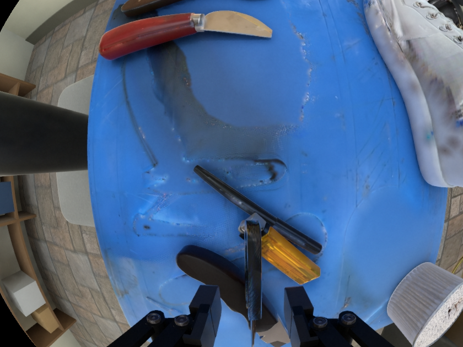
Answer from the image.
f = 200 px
The yellow lighter is located 6.5 centimeters from the end effector's fingertips.
To bring the tool in line with the white sneaker at pixel (436, 101), nudge it right.
In the wrist camera view, aligning the jaws with the black thread snipper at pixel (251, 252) takes a move of 0.1 centimeters to the left and 0.7 centimeters up.
For the TCP to aim directly at the red handled knife at pixel (156, 34), the required in-plane correction is 8.5 centimeters to the left and 17.9 centimeters up.
